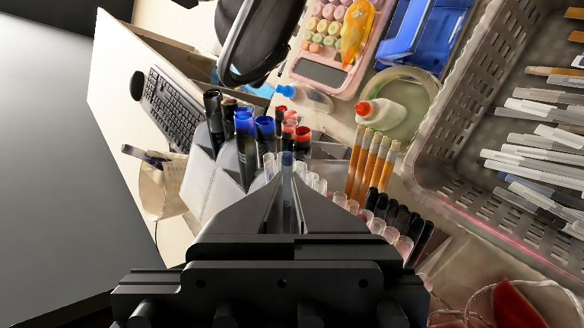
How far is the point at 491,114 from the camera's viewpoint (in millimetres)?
254

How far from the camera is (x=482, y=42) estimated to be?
20.4 centimetres

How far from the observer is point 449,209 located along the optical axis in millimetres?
217

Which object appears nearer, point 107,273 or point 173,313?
point 173,313

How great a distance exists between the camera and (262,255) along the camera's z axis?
0.254 ft

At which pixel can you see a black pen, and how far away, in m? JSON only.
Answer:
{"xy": [427, 229], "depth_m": 0.153}

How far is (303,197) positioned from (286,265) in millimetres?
48

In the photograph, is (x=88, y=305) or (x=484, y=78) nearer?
(x=484, y=78)

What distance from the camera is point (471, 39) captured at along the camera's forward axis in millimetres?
207

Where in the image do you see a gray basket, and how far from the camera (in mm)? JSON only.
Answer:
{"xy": [421, 181], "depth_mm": 240}

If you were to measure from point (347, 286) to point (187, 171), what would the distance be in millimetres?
231

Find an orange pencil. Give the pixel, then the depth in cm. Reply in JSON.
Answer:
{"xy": [373, 147], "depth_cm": 20.9}

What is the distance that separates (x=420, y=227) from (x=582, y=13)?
22.5 centimetres

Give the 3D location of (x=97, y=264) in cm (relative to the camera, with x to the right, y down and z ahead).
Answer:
(-52.6, 27.3, 70.4)

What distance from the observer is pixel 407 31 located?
250mm

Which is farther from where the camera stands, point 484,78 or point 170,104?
point 170,104

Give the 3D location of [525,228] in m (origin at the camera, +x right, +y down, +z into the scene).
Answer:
(0.188, 0.052, 0.209)

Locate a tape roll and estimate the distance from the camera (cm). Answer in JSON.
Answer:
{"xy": [374, 86], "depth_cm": 30.7}

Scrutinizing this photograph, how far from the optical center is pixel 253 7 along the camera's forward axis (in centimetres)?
66.6

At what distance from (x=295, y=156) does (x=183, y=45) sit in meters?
1.755

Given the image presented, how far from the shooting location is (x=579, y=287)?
16.8cm
